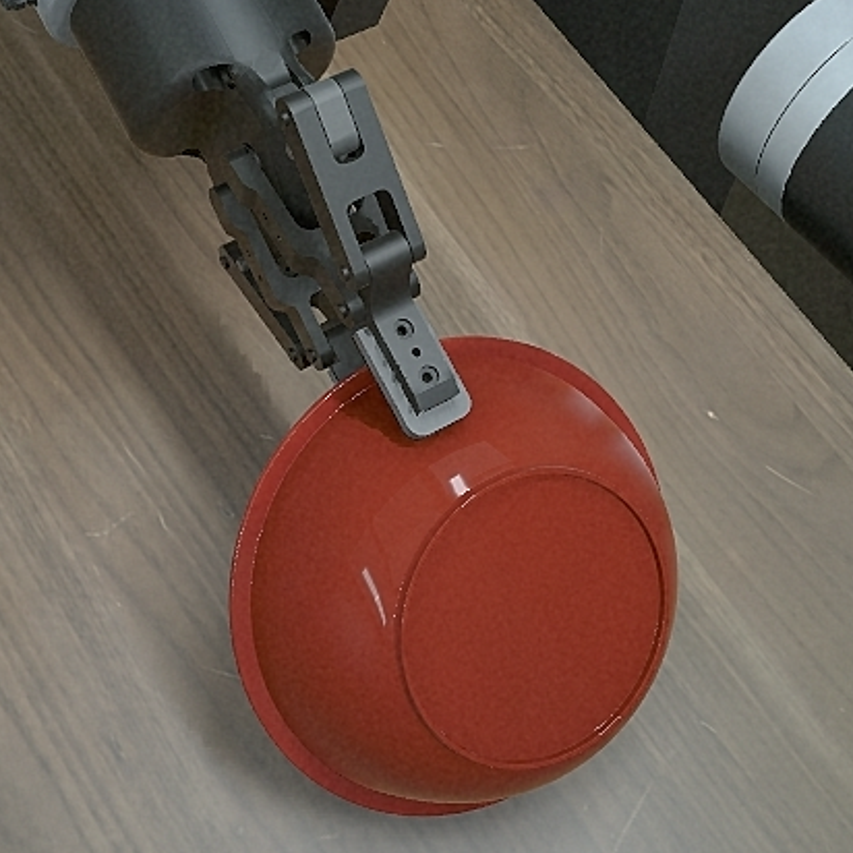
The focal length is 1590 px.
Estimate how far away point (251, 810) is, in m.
0.55
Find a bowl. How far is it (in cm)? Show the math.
Pixel: (464, 541)
Edges: (234, 652), (664, 502)
Size in pixels = sqrt((664 - 234)^2 + (652 - 502)^2) = 455 px
Physical size ≈ 14.5 cm
Distance = focal length * physical size / size in pixels = 1590 * 14.5 / 455 = 50.7 cm
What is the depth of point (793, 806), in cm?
56.0
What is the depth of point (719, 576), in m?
0.60
